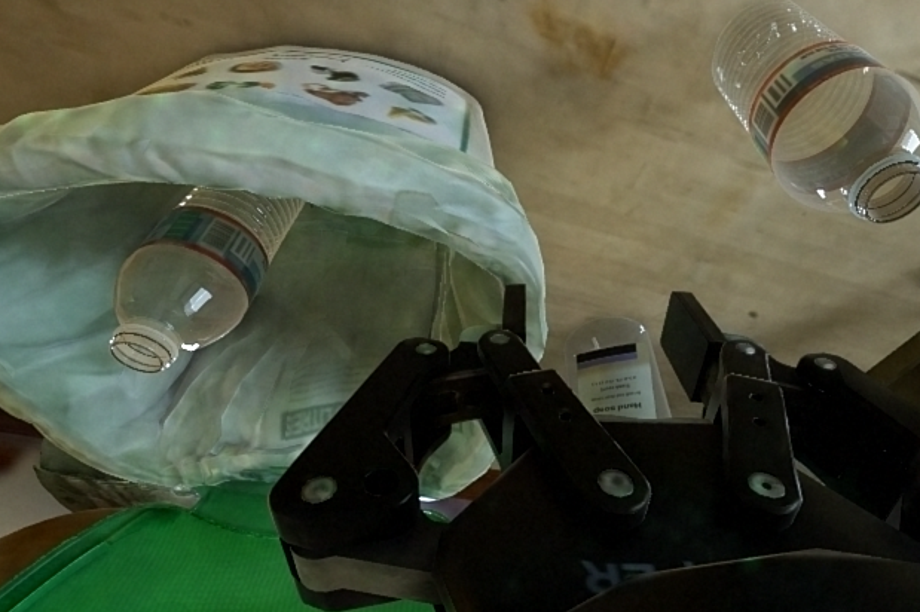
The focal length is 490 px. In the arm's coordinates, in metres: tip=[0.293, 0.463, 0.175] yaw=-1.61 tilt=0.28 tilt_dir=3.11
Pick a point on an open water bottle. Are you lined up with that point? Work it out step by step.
Open water bottle: pixel (240, 229)
Where the gripper would land: (556, 72)
Gap right in the picture ~ -0.194 m
Gap up in the picture ~ -0.062 m
Picture right, in the arm's axes = (cos(yaw), sin(yaw)) = (cos(-1.61), sin(-1.61)) = (-0.039, -0.999)
Picture up, in the arm's axes = (-sin(yaw), cos(yaw)) = (0.999, -0.039)
Move = gap right * picture right + gap up * picture up = -0.194 * (-0.039, -0.999) + (-0.062) * (0.999, -0.039) = (-0.054, 0.196) m
New position = tip + move = (0.293, 0.463) + (-0.054, 0.196) = (0.239, 0.659) m
Length of the move = sqrt((-0.054)**2 + 0.196**2) = 0.203 m
Lined up (within 0.02 m)? 0.203 >= 0.02, so no
